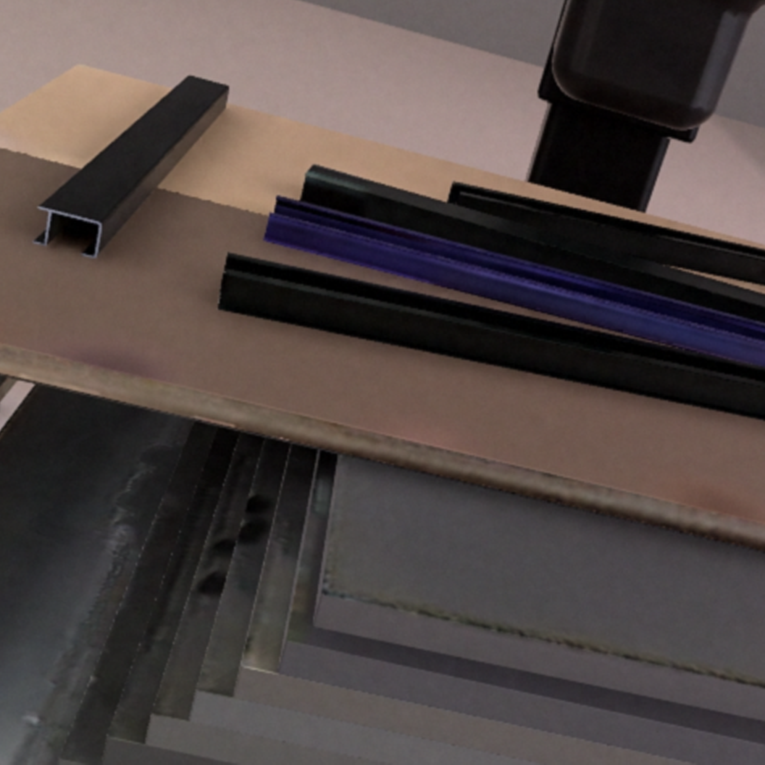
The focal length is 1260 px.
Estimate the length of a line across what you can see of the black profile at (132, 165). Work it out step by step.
Actual span: about 4.7 cm
Edges: (110, 143), (155, 188)
Span in pixels = sqrt((155 - 110)^2 + (188 - 143)^2) = 64 px
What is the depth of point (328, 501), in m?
0.639
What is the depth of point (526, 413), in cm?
71.4
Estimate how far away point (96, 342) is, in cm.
64.8
